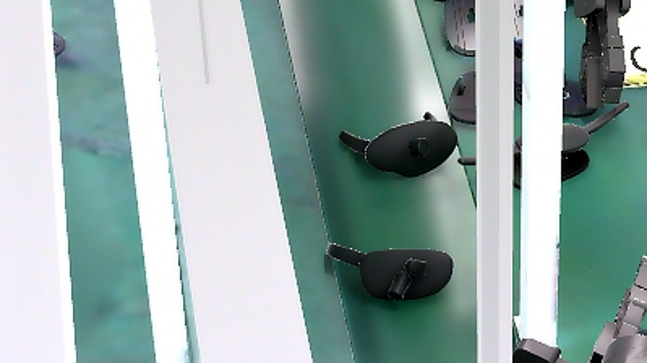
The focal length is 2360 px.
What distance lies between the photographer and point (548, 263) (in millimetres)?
2941

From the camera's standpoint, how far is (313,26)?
3.66 meters

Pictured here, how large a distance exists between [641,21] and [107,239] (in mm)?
916

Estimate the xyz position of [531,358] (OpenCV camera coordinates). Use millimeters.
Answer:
(236, 202, 2676)

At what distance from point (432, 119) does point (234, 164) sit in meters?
1.98

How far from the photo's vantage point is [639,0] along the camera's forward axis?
11.968 feet

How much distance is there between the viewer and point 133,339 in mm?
3088

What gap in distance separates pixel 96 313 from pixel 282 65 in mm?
610

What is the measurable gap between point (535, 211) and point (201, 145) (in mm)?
1463

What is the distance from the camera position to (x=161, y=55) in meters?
1.54

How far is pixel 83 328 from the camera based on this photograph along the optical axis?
3110 mm

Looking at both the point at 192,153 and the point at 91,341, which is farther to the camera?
the point at 91,341

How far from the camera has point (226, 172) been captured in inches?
56.68

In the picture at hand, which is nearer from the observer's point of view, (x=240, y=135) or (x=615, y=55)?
(x=240, y=135)

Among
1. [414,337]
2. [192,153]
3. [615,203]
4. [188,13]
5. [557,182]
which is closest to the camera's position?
[192,153]

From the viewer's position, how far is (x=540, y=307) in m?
2.98

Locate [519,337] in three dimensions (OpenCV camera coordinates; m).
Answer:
(0.254, 0.203, 3.056)
